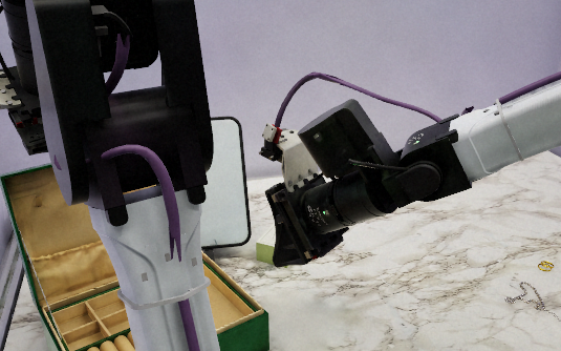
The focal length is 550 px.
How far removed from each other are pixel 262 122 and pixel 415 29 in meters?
0.36

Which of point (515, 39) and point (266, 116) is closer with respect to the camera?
point (266, 116)

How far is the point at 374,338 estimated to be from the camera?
709 mm

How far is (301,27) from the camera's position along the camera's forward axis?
3.457 feet

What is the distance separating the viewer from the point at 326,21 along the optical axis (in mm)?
1063

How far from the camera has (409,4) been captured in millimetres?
1096

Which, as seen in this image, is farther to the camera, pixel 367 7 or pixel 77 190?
pixel 367 7

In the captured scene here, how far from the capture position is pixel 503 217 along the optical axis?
3.280 feet

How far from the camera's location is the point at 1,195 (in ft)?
3.32

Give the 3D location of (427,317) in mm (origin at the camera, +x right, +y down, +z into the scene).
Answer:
(198, 192, 747)

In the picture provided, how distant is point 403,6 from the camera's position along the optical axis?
1.09 m

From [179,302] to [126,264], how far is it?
4.0 centimetres

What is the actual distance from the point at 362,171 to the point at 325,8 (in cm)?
56.8

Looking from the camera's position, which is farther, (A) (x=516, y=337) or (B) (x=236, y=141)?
(B) (x=236, y=141)

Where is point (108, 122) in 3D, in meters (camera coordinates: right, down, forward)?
(-0.099, -0.030, 0.313)

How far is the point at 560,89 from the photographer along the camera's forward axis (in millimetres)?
496

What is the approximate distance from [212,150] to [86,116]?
0.08m
